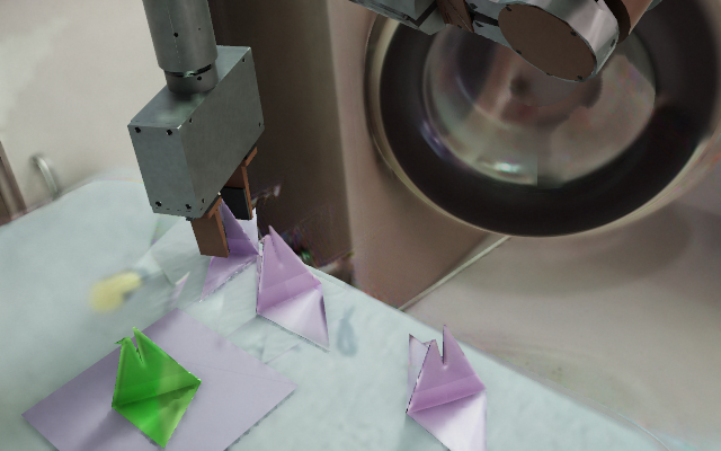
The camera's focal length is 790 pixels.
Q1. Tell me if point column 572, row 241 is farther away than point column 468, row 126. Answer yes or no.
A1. Yes.

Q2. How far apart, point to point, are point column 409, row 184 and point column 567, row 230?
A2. Around 0.249 m, point to point.

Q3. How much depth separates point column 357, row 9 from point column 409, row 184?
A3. Something like 0.161 m.

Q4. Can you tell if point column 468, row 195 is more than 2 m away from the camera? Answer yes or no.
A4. No.

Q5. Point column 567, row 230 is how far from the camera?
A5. The depth is 1.202 m.

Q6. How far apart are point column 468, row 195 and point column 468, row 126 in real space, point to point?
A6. Estimated: 0.101 m.

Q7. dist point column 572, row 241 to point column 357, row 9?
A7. I'd say 0.699 m.

